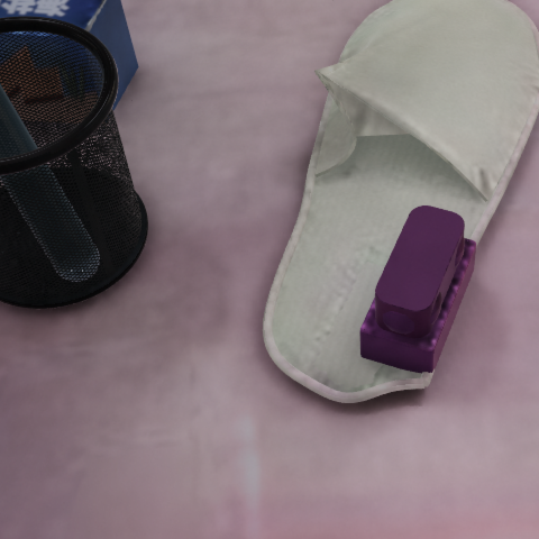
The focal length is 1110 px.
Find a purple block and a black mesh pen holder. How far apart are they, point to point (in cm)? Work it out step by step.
Purple block: pixel (422, 259), depth ≈ 45.1 cm
Black mesh pen holder: pixel (6, 275), depth ≈ 47.8 cm
Offset across the image ≈ 17.9 cm
Depth offset = 47.8 - 45.1 = 2.7 cm
Distance = √(offset across the image² + depth offset²) = √(17.9² + 2.7²) = 18.1 cm
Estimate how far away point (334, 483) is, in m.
0.437
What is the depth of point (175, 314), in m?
0.490
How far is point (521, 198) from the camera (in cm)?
53.1
